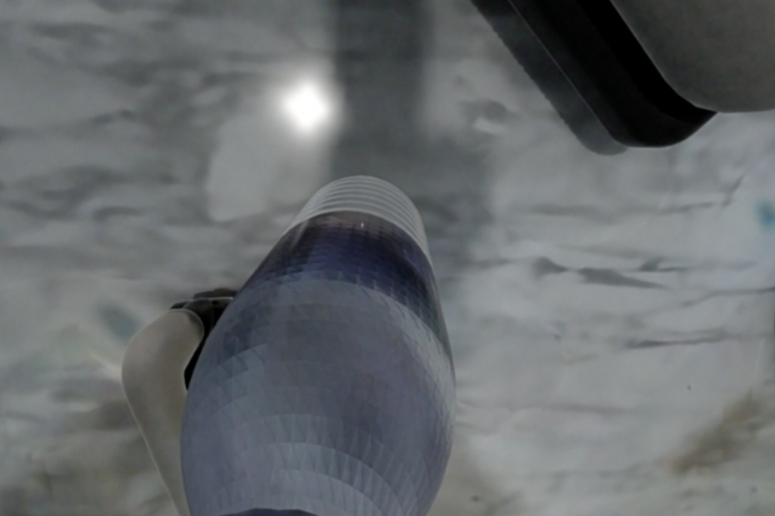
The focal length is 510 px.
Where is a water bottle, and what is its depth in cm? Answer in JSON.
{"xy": [344, 436], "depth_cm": 7.7}
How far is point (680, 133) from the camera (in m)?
0.279
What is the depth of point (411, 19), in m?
0.349
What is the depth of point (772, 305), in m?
0.433
